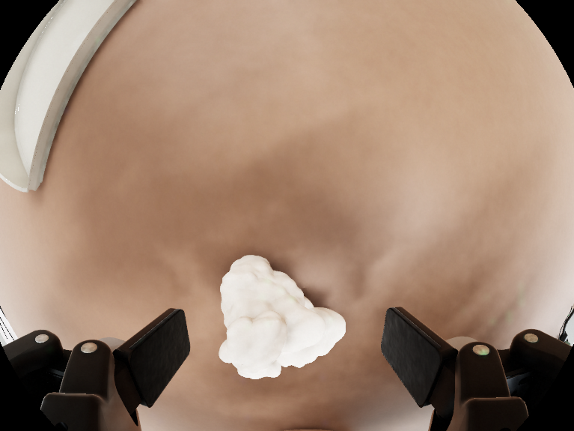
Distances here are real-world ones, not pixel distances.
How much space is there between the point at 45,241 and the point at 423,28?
0.298m

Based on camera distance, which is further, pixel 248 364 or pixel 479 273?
pixel 479 273

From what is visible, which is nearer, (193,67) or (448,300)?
(193,67)

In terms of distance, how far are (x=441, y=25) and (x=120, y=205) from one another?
0.208m

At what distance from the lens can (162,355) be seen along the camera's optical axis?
52 millimetres

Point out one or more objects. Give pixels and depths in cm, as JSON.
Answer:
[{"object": "white crumpled paper", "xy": [273, 301], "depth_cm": 7.0}]

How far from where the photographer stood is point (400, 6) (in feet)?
0.220

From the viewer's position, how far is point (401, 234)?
3.56 inches

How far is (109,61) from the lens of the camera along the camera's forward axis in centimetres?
7.3

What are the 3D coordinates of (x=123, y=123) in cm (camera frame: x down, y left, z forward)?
(-4.7, 8.3, 8.1)

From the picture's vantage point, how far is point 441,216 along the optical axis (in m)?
0.089

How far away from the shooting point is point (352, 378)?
0.109m

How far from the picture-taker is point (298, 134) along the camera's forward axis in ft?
0.272

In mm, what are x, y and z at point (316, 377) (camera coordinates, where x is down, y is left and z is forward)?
(101, -19, 108)

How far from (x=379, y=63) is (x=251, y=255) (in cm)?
10.5

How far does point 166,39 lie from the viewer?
0.073 m

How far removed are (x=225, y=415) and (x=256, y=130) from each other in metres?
0.208
